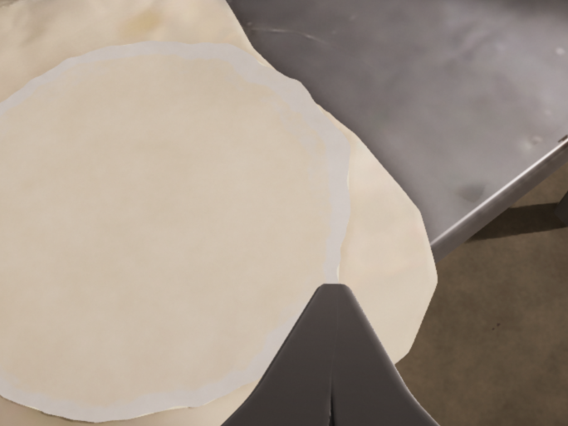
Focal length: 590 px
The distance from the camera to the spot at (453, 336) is 34 in.
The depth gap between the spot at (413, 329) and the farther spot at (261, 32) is 3 in.
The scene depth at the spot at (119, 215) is 11 in.
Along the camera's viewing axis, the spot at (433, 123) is 12 in out.
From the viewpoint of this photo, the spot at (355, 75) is 13 in away.
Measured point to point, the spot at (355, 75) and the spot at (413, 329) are 6 in apart.
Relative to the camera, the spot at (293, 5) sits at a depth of 14 in.
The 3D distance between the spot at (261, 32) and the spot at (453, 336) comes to 26 in.
